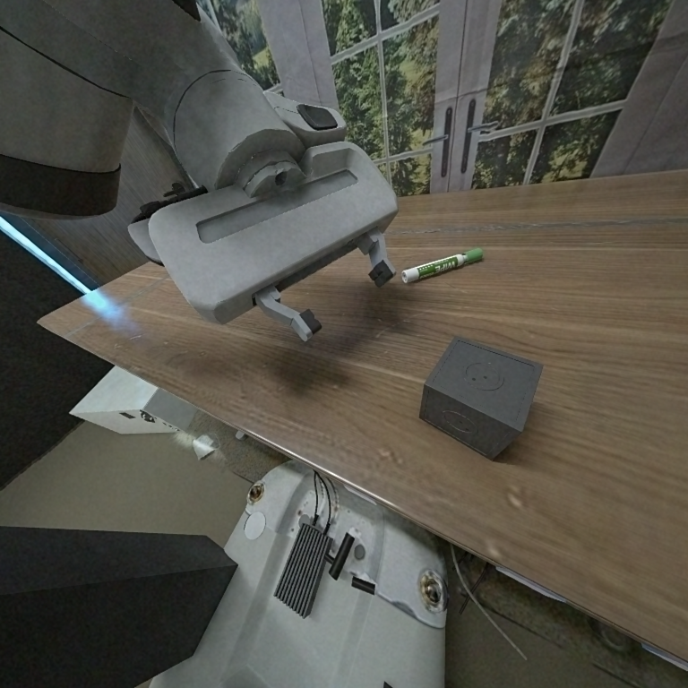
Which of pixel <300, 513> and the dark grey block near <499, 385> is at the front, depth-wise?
the dark grey block near <499, 385>
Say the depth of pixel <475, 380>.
136 millimetres
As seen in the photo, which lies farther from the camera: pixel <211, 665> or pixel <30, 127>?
pixel <211, 665>
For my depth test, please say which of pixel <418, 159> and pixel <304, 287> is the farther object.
pixel <418, 159>
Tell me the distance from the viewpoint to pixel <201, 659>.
424 millimetres
